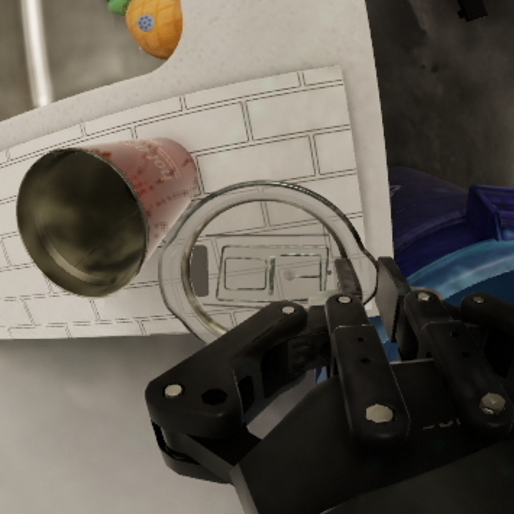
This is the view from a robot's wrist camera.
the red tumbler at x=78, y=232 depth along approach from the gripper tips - 0.077 metres
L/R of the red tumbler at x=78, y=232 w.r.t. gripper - left
